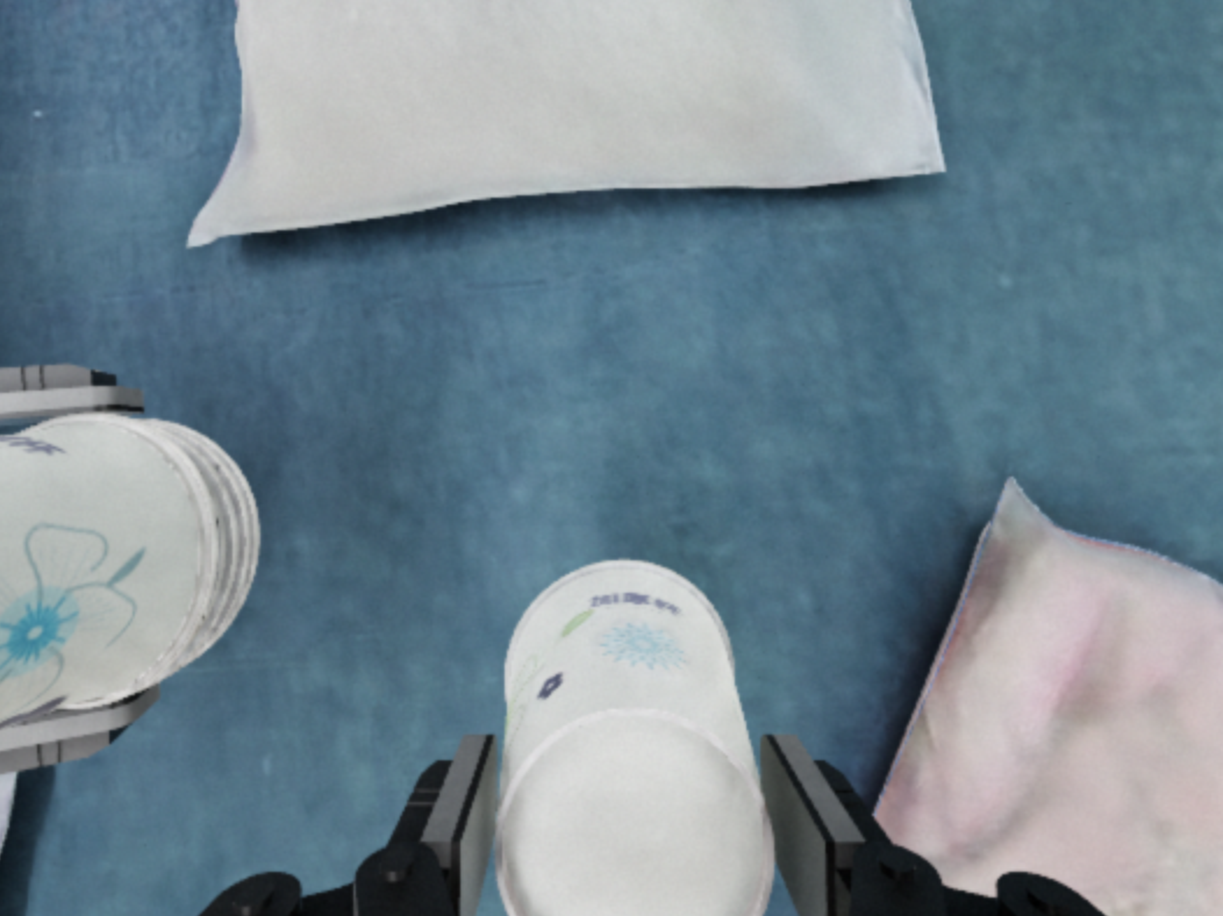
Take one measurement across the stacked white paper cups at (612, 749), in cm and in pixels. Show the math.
Actual span ≈ 5.1 cm
Opposite edges: (502, 749), (751, 749)
Span in the image = 751 - 502 = 249 px
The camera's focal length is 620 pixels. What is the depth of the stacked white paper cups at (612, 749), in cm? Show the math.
Distance = focal length × actual span / span in the image = 620 × 5.1 / 249 = 12.7 cm
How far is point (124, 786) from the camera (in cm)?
29.2
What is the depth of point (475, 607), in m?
0.295
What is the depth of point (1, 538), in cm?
11.2
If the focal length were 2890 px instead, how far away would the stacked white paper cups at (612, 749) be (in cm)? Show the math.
Distance = focal length × actual span / span in the image = 2890 × 5.1 / 249 = 59.2 cm
